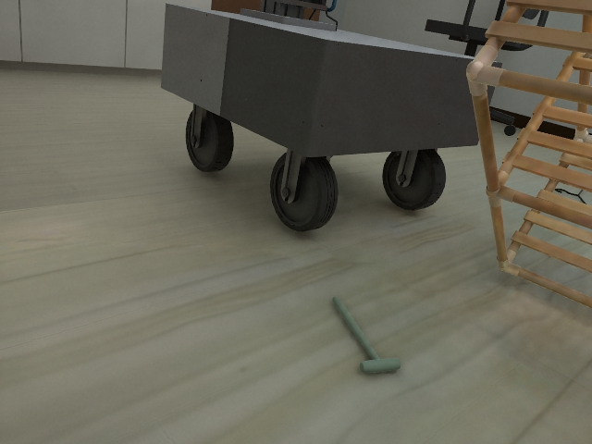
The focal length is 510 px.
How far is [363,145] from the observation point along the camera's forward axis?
948 mm

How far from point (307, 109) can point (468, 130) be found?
49.1cm

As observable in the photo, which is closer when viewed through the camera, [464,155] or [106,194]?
[106,194]

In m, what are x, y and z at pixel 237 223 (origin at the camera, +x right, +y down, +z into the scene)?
(-0.121, 0.003, 1.047)

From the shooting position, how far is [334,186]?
0.975 m

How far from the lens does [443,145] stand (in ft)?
3.681

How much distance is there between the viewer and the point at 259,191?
1.248 meters

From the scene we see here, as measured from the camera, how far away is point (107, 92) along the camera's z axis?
2005mm

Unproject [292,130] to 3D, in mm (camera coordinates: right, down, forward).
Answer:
(-6, -159, 885)

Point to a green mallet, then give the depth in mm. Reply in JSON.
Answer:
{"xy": [393, 362], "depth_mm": 674}

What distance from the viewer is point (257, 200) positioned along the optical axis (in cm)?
118.8

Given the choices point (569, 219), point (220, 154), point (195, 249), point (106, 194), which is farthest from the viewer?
point (220, 154)

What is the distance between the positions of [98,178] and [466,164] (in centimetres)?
130.8

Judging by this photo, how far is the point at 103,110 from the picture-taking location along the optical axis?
1734 mm

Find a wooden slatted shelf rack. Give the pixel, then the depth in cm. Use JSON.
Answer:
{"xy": [578, 149], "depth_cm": 74.5}

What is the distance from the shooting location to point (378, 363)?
2.187 feet

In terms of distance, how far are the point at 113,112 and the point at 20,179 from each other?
2.365 feet

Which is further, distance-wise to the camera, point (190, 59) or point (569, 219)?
point (190, 59)

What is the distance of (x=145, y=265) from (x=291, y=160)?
1.118 feet
